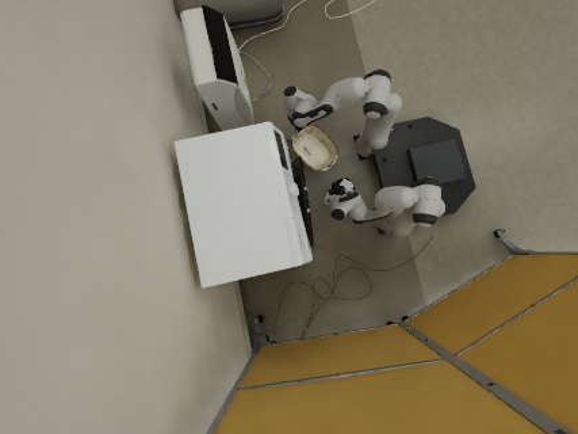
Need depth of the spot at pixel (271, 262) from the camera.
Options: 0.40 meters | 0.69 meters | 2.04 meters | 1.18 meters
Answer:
1.18 meters
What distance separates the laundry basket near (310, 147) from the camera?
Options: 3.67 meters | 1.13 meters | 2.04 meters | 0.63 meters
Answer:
2.04 meters
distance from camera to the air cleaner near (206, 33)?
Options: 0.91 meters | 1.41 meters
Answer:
1.41 meters
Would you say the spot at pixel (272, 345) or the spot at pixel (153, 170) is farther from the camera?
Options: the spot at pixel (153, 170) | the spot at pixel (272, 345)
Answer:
the spot at pixel (272, 345)
